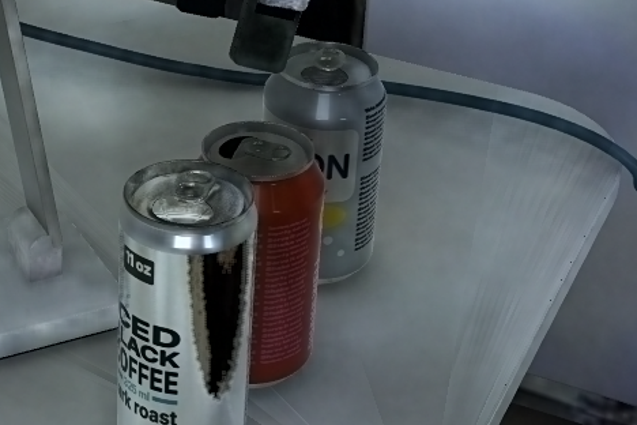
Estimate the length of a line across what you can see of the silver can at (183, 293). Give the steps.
Actual size ≈ 5.6 cm
Endpoints: (118, 293), (253, 294)
Apparent size = √((253 - 118)² + (294 - 293)²) = 135 px
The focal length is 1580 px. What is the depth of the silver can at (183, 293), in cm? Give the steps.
Depth = focal length × actual size / apparent size = 1580 × 5.6 / 135 = 65.5 cm
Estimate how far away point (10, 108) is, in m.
0.803
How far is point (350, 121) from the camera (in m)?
0.818
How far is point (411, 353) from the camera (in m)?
0.819
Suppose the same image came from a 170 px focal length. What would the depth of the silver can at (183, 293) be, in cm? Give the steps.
Depth = focal length × actual size / apparent size = 170 × 5.6 / 135 = 7.1 cm
